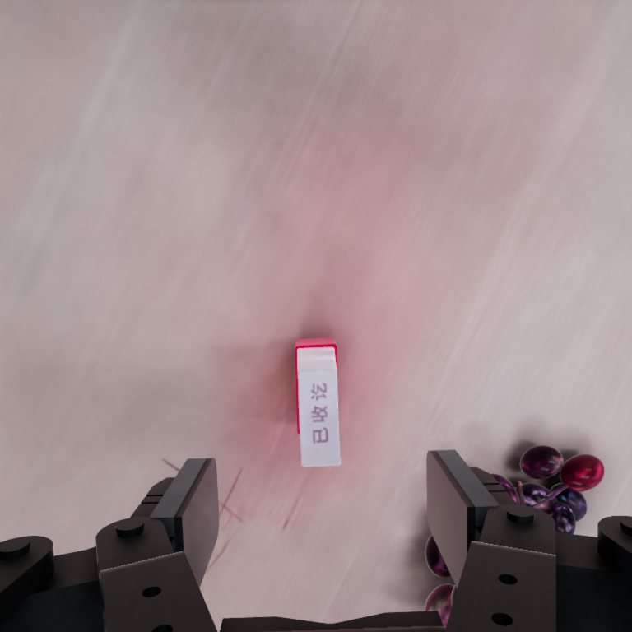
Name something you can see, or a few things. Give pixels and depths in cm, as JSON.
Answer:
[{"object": "white stamp", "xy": [322, 431], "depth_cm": 18.8}]

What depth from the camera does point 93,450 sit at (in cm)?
25.3

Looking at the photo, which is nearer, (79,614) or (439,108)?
(79,614)

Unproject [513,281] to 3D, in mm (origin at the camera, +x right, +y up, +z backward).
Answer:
(89, 15, -250)

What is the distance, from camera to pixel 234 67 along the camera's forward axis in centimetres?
23.8

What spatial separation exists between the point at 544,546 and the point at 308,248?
0.173 m

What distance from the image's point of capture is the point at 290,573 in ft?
0.856

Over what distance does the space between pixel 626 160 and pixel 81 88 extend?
0.785 ft

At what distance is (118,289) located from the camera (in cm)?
24.6

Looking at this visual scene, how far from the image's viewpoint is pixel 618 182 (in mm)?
247

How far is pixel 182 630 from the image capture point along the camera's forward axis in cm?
6.7

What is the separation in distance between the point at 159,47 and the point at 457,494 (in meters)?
0.216

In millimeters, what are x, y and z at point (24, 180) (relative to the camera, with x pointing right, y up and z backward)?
(-126, 59, -241)

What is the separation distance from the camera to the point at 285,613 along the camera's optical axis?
26.3cm

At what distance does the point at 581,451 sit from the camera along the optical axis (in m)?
0.258

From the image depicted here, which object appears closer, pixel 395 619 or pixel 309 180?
pixel 395 619

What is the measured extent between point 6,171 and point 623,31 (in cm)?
27.3

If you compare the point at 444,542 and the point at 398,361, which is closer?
the point at 444,542
